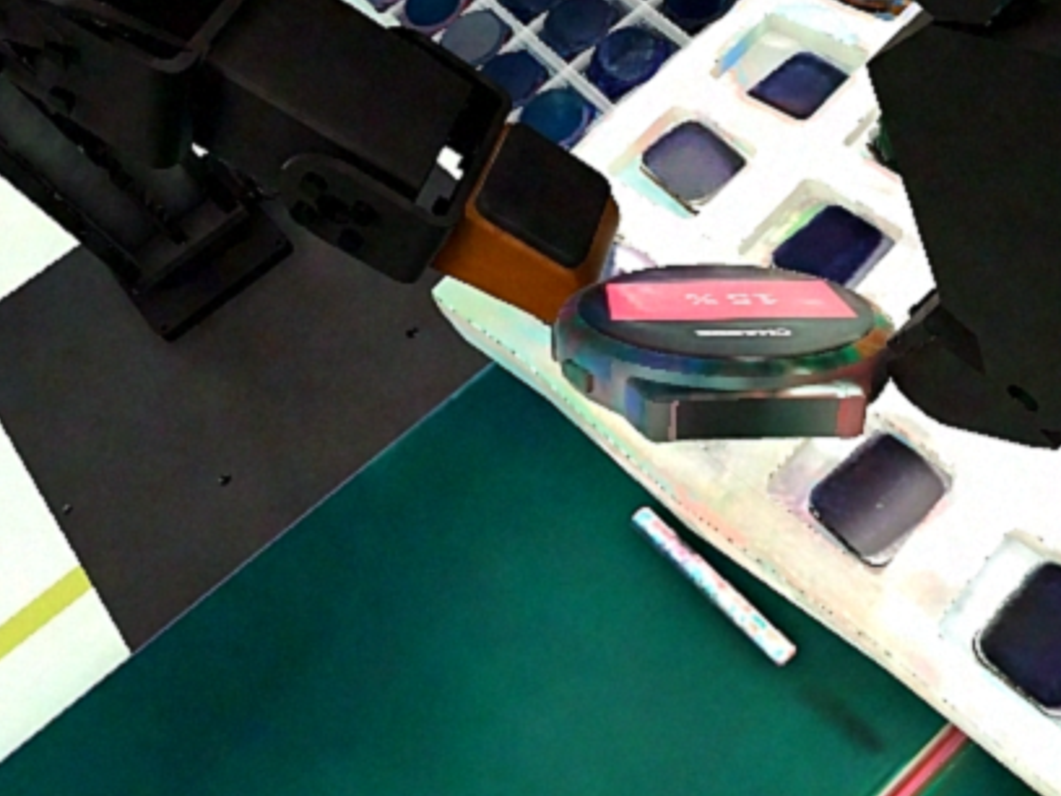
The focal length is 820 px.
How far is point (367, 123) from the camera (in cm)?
13.1
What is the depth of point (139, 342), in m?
0.87
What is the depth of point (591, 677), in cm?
32.5
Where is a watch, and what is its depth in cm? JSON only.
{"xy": [620, 344], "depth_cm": 11.6}
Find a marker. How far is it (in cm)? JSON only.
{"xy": [739, 610], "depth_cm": 31.9}
